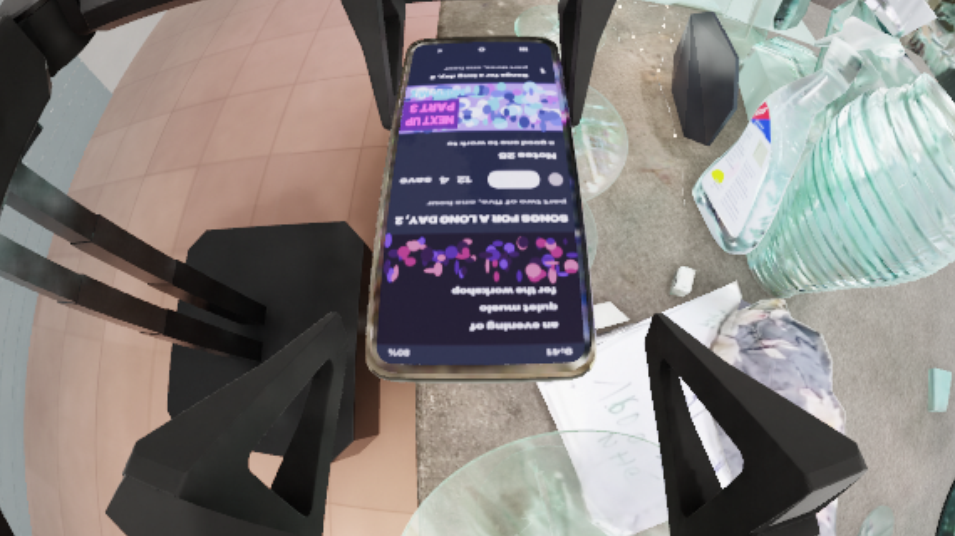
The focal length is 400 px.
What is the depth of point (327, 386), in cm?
10.9
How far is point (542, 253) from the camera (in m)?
0.131
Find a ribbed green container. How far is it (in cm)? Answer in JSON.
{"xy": [900, 161], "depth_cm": 16.1}
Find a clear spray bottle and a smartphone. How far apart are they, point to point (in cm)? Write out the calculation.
Clear spray bottle: pixel (746, 208), depth ≈ 32.1 cm
Smartphone: pixel (485, 201), depth ≈ 13.7 cm
Gap across the image ≈ 23.9 cm
Depth gap = 32.1 - 13.7 = 18.4 cm
Total distance = √(gap across the image² + depth gap²) = √(23.9² + 18.4²) = 30.2 cm
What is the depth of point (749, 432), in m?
0.065
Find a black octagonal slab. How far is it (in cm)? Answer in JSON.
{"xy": [711, 96], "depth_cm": 36.0}
